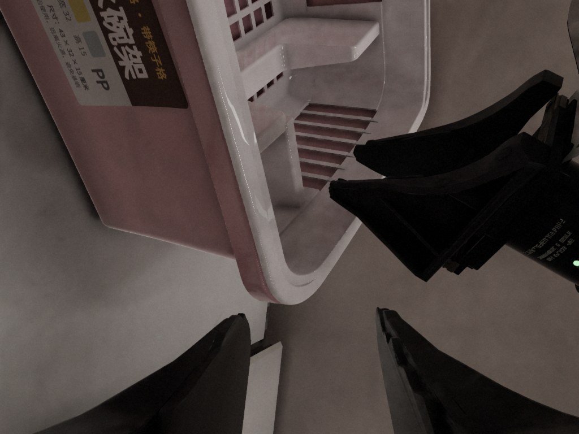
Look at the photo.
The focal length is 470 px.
> The point at (38, 151) or the point at (380, 328): which one is nearer the camera?
The point at (380, 328)
> The point at (354, 240) or the point at (168, 262): which one is nearer the camera?
The point at (168, 262)
> The point at (40, 376) or the point at (170, 13): which one is nearer the camera?
The point at (170, 13)
